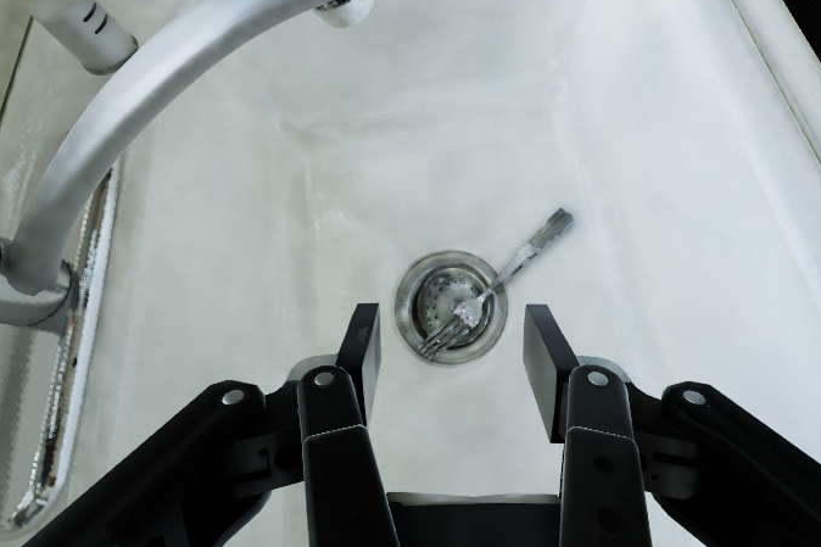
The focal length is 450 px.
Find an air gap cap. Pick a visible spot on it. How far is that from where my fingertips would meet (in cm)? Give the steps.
Where the fingertips would meet: pixel (450, 326), depth: about 15.0 cm
Air gap cap: pixel (99, 42), depth: about 34.2 cm
Ahead = object depth - fingertip depth = 34.2 - 15.0 = 19.2 cm
Right of the fingertips: about -25.5 cm
Down from the fingertips: about -16.5 cm
Straight-line distance = sqrt(ahead^2 + right^2 + down^2) = sqrt(19.2^2 + (-25.5)^2 + (-16.5)^2) = 35.9 cm
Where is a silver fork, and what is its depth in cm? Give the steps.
Location: (546, 235)
Edge pixels: (428, 354), (570, 213)
Span in the image = sqrt((570 - 428)^2 + (354 - 213)^2) = 200 px
Real span: about 20.2 cm
Depth = focal length * real span / span in the image = 450 * 20.2 / 200 = 45.5 cm
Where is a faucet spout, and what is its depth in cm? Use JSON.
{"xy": [54, 210], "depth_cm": 20.4}
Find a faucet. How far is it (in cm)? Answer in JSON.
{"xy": [23, 352], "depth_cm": 26.1}
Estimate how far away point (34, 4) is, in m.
0.32
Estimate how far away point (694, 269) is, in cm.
33.1
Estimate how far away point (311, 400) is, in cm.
9.4
